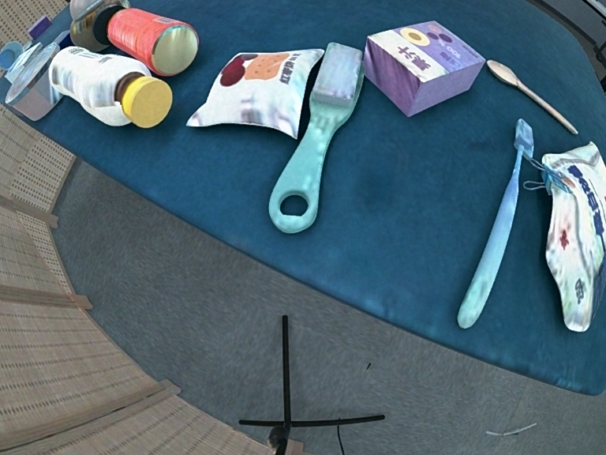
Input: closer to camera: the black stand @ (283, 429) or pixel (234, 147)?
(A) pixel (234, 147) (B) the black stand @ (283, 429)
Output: (A) pixel (234, 147)
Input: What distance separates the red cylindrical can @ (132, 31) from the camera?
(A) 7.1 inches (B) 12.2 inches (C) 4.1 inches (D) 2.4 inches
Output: (A) 7.1 inches
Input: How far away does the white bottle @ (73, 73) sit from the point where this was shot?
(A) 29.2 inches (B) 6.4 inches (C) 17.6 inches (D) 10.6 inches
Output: (B) 6.4 inches
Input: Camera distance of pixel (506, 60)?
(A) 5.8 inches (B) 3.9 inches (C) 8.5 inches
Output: (C) 8.5 inches
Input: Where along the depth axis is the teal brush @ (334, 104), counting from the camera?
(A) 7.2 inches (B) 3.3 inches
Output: (A) 7.2 inches
